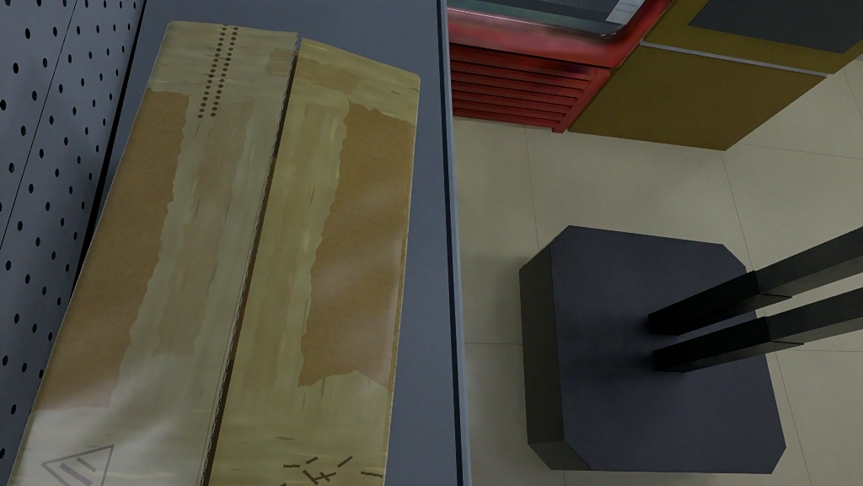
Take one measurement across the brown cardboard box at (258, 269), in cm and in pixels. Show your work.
True span ~ 14.7 cm
Edges: (87, 252), (404, 284)
Span in the image = sqrt((404 - 87)**2 + (284 - 252)**2) = 319 px
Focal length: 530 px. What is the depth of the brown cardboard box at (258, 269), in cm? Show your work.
Distance from the camera = focal length * true span / span in the image = 530 * 14.7 / 319 = 24.4 cm
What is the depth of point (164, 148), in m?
0.268
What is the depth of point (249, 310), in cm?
24.2
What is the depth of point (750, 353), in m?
1.106
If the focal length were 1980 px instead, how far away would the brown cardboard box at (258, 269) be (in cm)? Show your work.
Distance from the camera = focal length * true span / span in the image = 1980 * 14.7 / 319 = 91.2 cm
